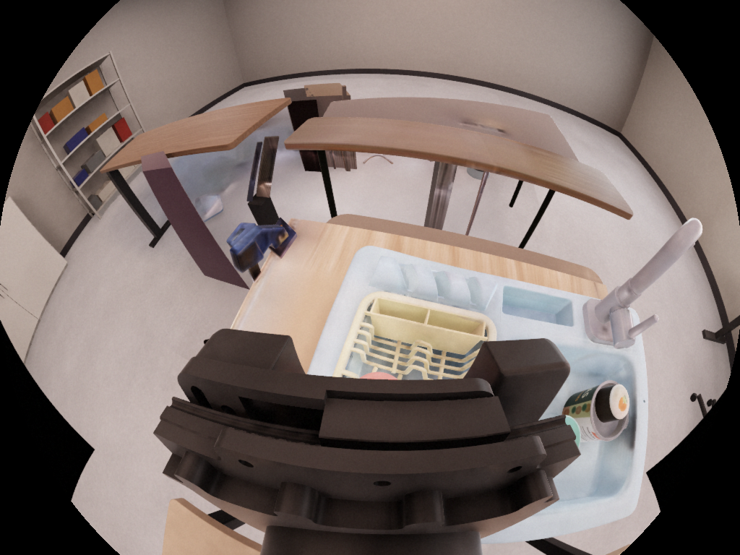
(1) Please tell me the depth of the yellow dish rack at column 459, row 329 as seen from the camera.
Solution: about 247 millimetres
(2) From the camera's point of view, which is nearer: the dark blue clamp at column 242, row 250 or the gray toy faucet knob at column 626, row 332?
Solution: the gray toy faucet knob
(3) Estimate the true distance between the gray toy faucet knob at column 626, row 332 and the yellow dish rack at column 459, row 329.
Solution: about 181 millimetres
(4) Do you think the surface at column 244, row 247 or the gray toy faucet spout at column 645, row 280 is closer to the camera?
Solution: the gray toy faucet spout at column 645, row 280
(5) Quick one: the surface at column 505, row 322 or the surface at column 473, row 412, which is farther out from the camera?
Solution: the surface at column 505, row 322
